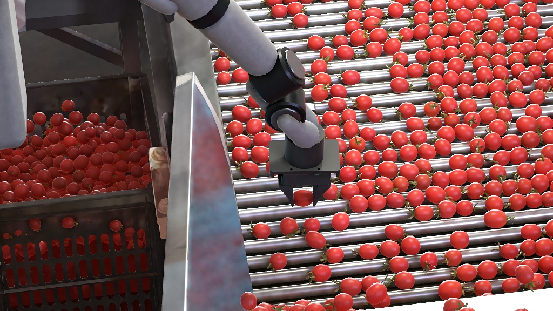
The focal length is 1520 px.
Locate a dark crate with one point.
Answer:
[144, 216]

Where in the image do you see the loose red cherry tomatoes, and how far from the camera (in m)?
(514,142), 2.404 m

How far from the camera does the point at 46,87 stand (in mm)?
2976

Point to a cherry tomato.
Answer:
(384, 143)

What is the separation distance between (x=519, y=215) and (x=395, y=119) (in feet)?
0.942

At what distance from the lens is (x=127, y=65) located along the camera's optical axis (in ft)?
11.465

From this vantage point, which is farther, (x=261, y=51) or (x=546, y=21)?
(x=546, y=21)

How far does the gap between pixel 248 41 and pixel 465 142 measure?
1.798ft

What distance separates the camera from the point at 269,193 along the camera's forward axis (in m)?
2.347

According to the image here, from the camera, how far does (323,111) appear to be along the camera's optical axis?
8.180 ft

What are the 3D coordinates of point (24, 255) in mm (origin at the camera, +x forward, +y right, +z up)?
(2620, -435, -172)

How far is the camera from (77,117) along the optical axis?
2.900m

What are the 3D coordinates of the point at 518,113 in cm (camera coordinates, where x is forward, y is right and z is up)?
(247.9, 39.4, 6.9)

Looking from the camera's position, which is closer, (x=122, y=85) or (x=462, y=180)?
(x=462, y=180)

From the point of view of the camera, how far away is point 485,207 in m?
2.335

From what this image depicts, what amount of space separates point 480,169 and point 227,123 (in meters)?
0.450

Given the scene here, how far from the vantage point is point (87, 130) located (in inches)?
111.42

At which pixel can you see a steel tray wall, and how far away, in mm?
(201, 248), 1960 mm

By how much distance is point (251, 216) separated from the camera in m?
2.319

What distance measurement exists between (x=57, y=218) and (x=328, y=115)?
511mm
